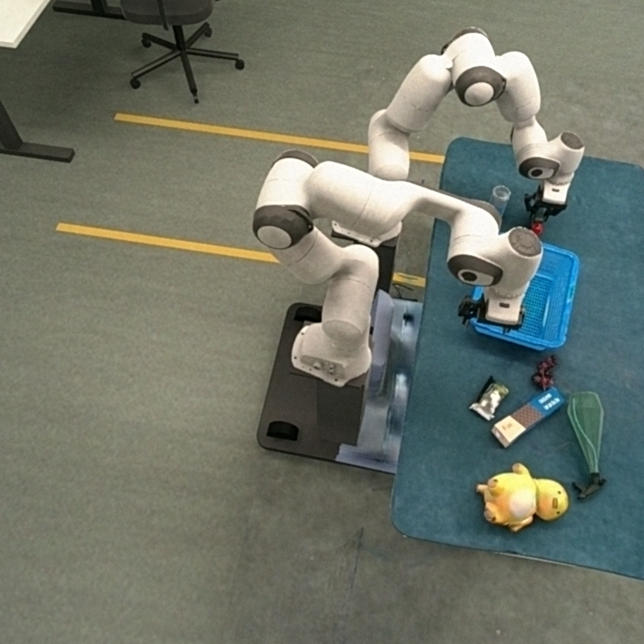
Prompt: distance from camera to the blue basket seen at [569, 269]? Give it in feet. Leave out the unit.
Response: 6.0

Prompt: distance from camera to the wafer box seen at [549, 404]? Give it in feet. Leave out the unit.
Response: 5.4

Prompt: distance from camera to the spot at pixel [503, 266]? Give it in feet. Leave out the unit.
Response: 4.0

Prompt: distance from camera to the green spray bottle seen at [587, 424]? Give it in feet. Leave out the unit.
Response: 5.2

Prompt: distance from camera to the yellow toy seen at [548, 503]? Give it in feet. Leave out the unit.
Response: 4.9

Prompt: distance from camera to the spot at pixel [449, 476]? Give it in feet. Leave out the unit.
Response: 5.2

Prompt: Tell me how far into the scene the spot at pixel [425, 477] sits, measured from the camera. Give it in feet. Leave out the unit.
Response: 5.2

